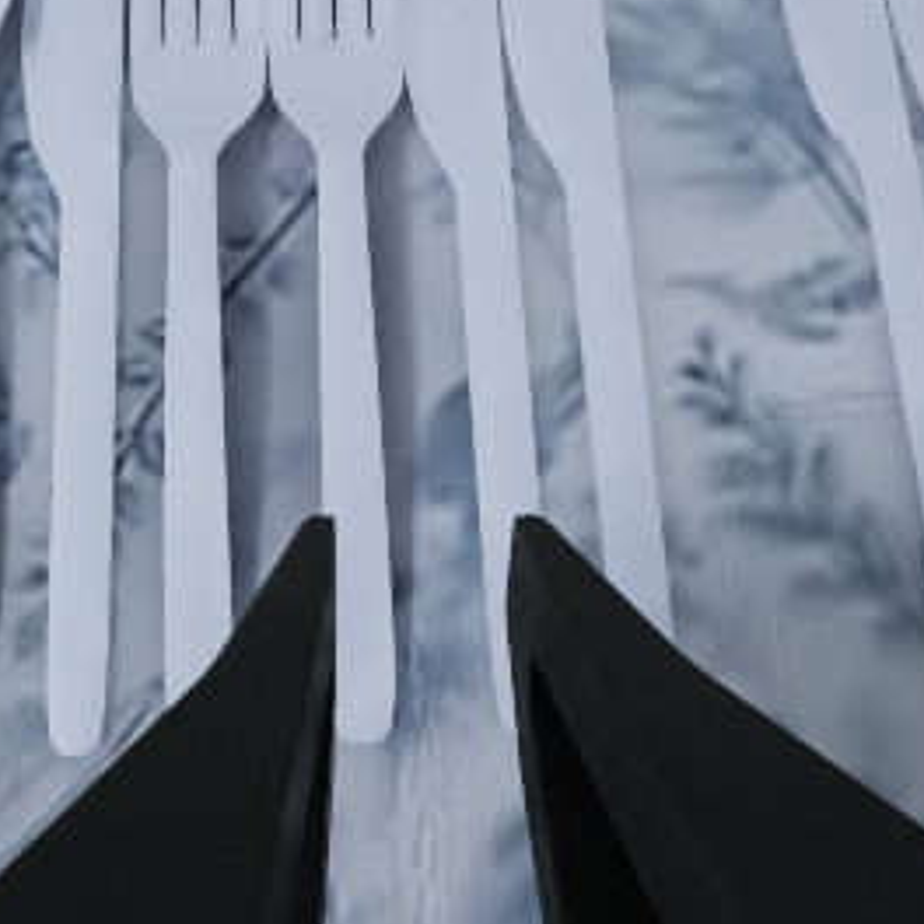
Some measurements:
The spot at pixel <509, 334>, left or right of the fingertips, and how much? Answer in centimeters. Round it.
Right: 2 cm.
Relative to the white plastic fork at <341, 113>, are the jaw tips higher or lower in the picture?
Lower.
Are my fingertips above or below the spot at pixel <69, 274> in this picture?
Below.
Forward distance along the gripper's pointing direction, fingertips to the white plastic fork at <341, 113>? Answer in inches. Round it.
4 in.
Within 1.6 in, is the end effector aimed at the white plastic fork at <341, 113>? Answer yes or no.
Yes.
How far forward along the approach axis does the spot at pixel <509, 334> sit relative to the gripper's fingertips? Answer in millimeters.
70 mm.
